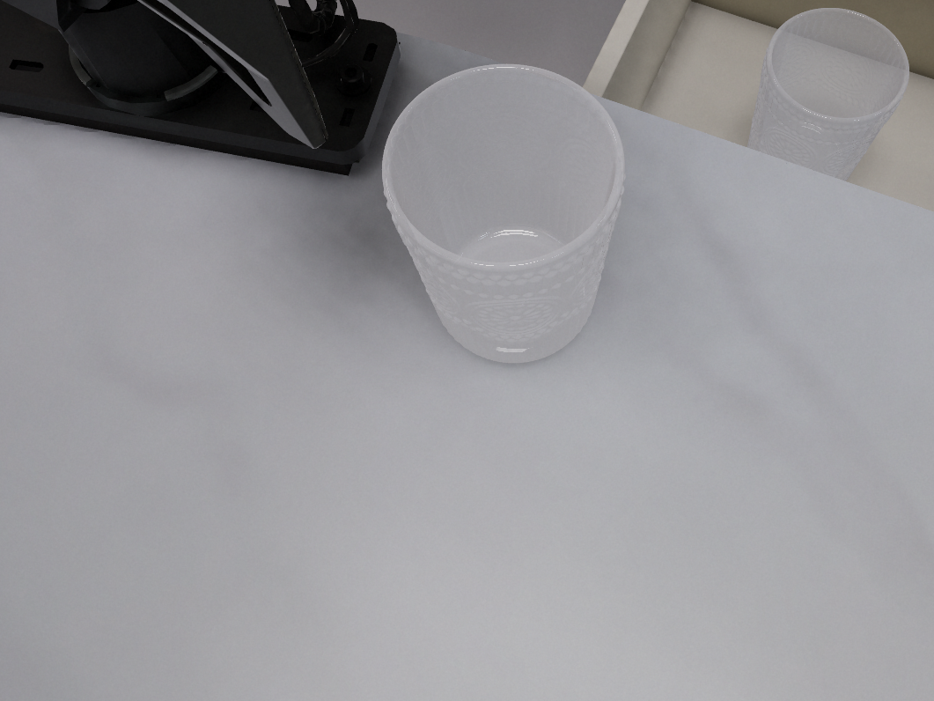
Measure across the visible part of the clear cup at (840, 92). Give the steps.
True size ≈ 7.5 cm
Edges: (762, 66), (894, 111)
Size in the image = √((894 - 762)² + (111 - 66)²) = 139 px
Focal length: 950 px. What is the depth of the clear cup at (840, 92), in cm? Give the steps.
Distance = focal length · true size / size in the image = 950 · 7.5 / 139 = 51.3 cm
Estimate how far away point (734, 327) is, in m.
0.390
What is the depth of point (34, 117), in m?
0.429
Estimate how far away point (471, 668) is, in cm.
33.6
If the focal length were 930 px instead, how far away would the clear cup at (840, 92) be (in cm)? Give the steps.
Distance = focal length · true size / size in the image = 930 · 7.5 / 139 = 50.2 cm
